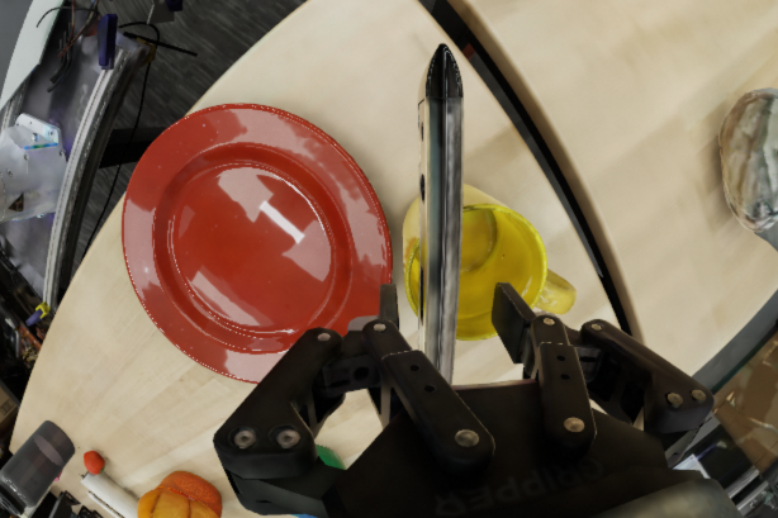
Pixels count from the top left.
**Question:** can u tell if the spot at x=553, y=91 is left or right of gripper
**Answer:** Right

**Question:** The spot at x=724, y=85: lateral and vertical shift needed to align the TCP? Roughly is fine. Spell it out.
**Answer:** Right: thirty-four centimetres, then up: seventeen centimetres

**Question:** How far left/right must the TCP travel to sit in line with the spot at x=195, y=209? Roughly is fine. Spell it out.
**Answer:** Left: twenty centimetres

